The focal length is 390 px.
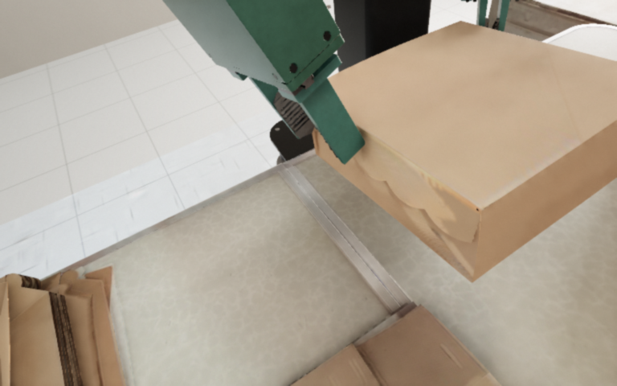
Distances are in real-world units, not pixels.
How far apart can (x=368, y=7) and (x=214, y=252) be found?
491 mm

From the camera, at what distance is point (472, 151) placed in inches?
10.36

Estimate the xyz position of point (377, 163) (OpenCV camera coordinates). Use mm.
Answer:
(53, -23, 299)

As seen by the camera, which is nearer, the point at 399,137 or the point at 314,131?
the point at 399,137

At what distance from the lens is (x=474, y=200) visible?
0.760ft

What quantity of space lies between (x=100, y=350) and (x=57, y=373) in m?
0.037

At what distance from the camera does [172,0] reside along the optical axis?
0.899ft

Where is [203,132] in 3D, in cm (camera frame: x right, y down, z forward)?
(-47.0, -27.2, 174.3)

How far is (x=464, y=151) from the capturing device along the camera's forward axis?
0.868 feet

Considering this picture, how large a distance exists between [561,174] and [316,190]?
265 millimetres

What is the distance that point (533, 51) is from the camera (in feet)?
1.131

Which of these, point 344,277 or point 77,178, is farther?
point 77,178

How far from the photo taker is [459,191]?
238 millimetres

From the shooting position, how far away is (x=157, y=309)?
0.386 metres

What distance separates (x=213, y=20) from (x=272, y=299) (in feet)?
0.834

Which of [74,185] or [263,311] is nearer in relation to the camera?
[263,311]

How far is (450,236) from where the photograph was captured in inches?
10.58
